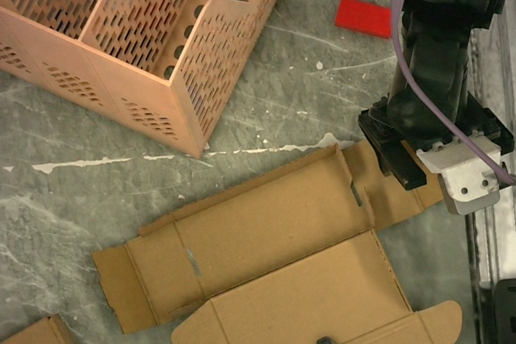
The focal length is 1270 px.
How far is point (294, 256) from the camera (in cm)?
126.1
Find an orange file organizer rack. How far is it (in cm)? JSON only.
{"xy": [74, 53], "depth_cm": 106.3}
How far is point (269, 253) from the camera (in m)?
1.263
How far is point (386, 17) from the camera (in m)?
1.293
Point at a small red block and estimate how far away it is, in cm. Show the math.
Position in the image: (351, 13)
Endpoints: (361, 32), (368, 3)
Size in pixels = √((368 - 361)² + (32 - 3)²) = 30 px
Physical size ≈ 3.1 cm
Distance from the camera = focal length · physical size / size in pixels = 1270 · 3.1 / 30 = 131.2 cm
